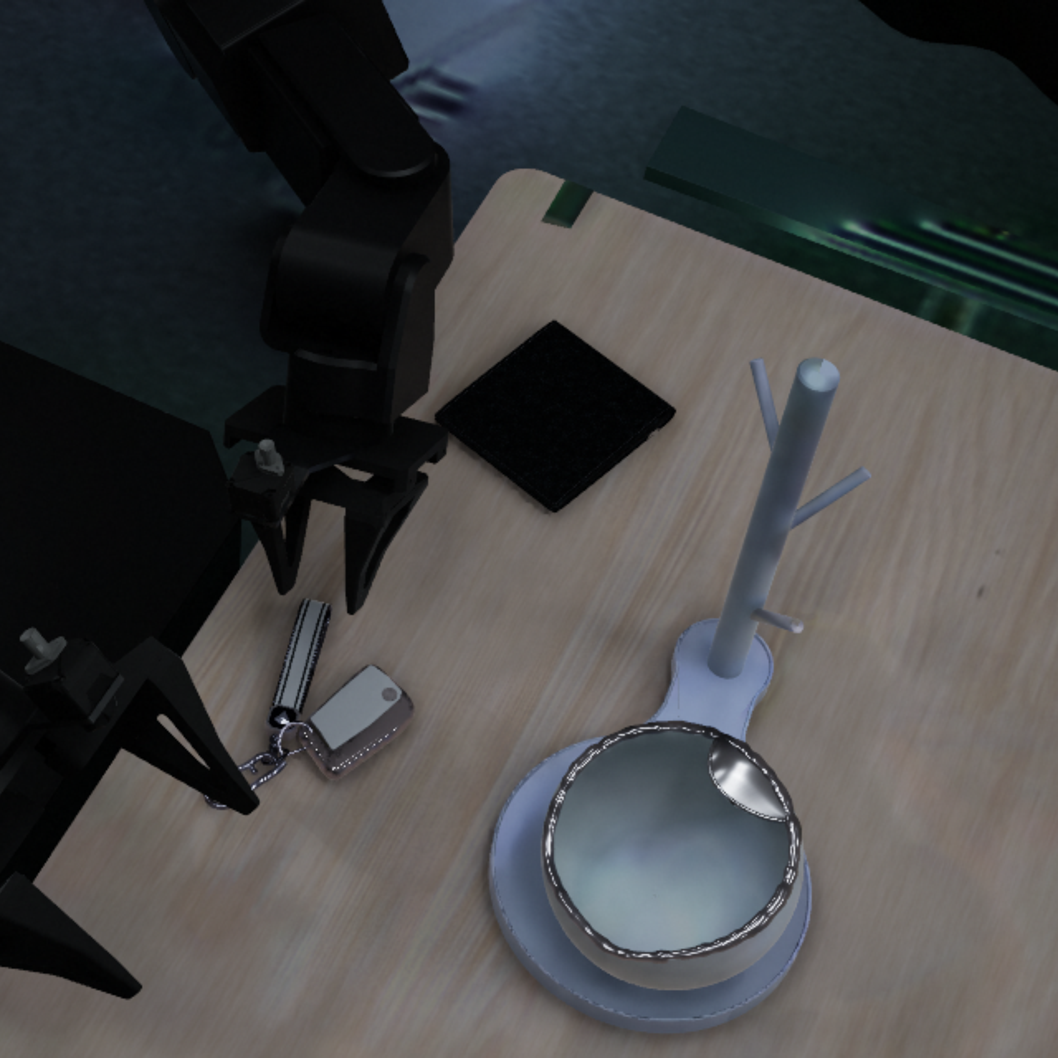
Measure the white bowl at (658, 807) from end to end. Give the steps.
Actual span ≈ 13.3 cm
Opposite edges: (671, 720), (671, 990)
Apparent span = 990 - 720 = 270 px
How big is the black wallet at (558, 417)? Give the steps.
Actual span ≈ 9.9 cm
Opposite edges: (492, 366), (617, 463)
Apparent span = √((617 - 492)² + (463 - 366)²) = 158 px
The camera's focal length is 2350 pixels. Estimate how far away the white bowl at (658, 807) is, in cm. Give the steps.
Distance from the camera = focal length × actual span / apparent span = 2350 × 13.3 / 270 = 115.8 cm
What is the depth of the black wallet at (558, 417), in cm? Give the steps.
Distance from the camera = focal length × actual span / apparent span = 2350 × 9.9 / 158 = 147.2 cm
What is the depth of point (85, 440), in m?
1.835
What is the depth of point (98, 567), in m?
1.763
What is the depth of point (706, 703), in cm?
130.0
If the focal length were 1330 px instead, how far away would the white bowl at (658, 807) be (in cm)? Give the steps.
Distance from the camera = focal length × actual span / apparent span = 1330 × 13.3 / 270 = 65.5 cm
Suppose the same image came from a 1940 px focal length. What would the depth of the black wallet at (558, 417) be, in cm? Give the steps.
Distance from the camera = focal length × actual span / apparent span = 1940 × 9.9 / 158 = 121.6 cm
